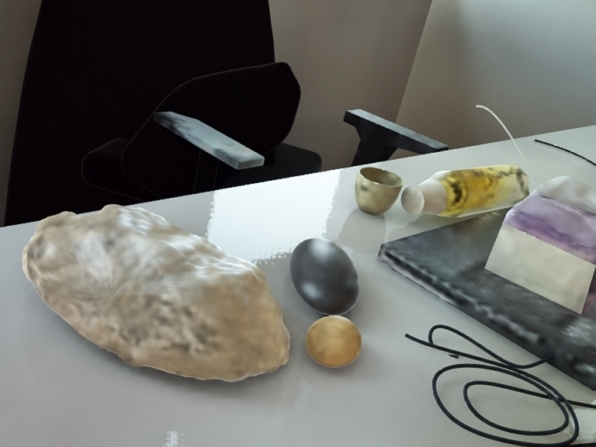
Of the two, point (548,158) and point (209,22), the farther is point (209,22).
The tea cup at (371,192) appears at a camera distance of 707 mm.
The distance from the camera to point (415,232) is 716 mm.
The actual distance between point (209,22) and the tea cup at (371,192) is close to 906 mm.
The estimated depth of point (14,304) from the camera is 448 mm.
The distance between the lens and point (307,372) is 453 mm.
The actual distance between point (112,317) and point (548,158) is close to 943 mm.
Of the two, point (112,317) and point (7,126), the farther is point (7,126).
